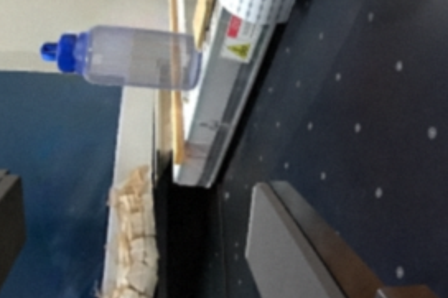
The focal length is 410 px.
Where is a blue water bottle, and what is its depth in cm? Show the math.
Location: (170, 61)
Opposite edges: (76, 52), (202, 63)
Size in pixels = √((202 - 76)² + (63 - 52)²) = 126 px
True size ≈ 20.3 cm
Depth = focal length · true size / size in pixels = 410 · 20.3 / 126 = 66.1 cm
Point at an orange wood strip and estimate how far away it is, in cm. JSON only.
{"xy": [178, 132], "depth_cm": 79.0}
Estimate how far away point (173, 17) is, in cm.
108.2
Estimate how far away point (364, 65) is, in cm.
35.8
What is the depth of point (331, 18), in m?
0.42
